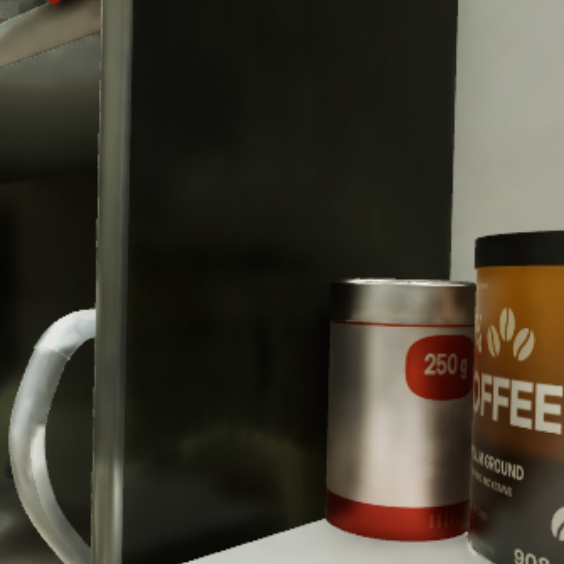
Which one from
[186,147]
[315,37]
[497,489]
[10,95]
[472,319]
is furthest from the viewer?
[10,95]

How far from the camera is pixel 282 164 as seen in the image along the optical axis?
454mm

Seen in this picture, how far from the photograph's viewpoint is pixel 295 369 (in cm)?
46.5

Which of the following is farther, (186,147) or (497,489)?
(186,147)

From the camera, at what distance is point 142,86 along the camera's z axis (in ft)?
1.247

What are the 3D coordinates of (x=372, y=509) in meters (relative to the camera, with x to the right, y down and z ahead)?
(0.050, 0.126, 0.422)

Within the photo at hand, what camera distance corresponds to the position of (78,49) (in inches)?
18.26

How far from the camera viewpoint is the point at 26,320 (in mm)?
1027

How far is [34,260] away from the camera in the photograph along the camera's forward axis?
1.015 meters

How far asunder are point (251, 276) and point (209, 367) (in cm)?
5.8

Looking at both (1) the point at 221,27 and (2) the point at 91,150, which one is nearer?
(1) the point at 221,27

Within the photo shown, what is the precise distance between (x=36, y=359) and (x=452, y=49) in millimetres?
381

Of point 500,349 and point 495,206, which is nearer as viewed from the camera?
point 500,349

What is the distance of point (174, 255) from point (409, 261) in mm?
217

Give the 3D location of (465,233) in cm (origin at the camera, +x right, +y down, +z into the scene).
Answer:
(14.8, -3.9, 61.8)

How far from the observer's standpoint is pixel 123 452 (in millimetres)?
374

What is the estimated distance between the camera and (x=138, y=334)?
0.380 metres

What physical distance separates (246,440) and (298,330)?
7.4 centimetres

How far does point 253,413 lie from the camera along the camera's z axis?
439 mm

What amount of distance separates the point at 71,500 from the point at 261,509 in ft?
1.867

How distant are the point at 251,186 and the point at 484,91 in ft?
0.874

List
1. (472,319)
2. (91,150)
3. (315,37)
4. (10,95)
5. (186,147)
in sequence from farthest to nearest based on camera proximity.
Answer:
(91,150) > (10,95) > (315,37) > (472,319) > (186,147)

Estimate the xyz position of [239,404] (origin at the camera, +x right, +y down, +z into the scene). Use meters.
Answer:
(-0.024, 0.069, 0.431)
